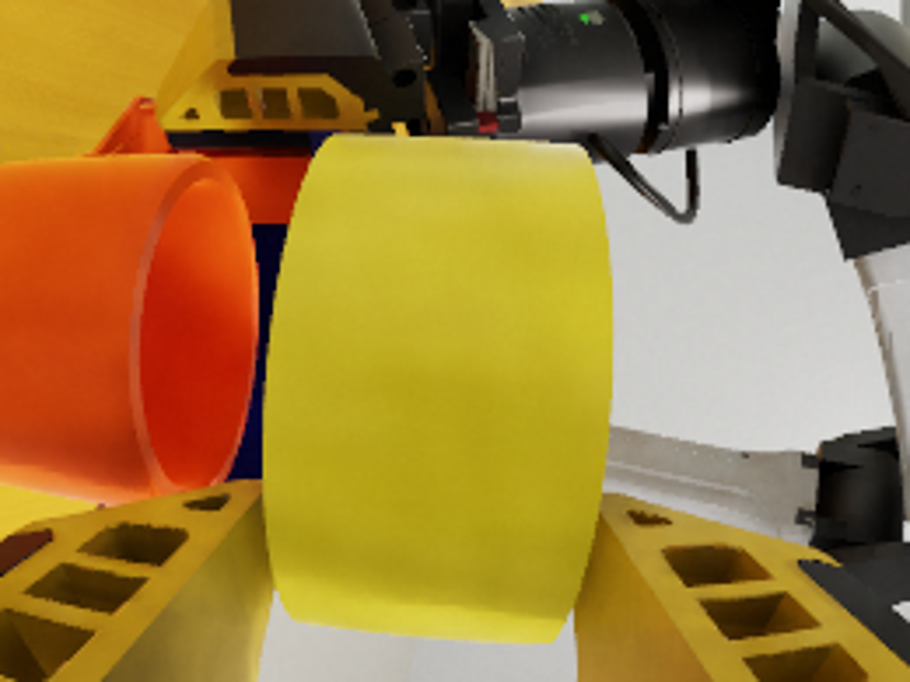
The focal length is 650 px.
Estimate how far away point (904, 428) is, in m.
0.219
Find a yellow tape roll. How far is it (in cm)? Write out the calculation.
Position in the image: (498, 281)
Endpoints: (266, 379), (612, 397)
Span in the image = √((612 − 266)² + (397 − 379)²) = 346 px
Physical span ≈ 4.5 cm
Depth = focal length × physical span ÷ span in the image = 650 × 4.5 ÷ 346 = 8.5 cm
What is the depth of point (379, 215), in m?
0.092
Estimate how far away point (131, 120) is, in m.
0.179
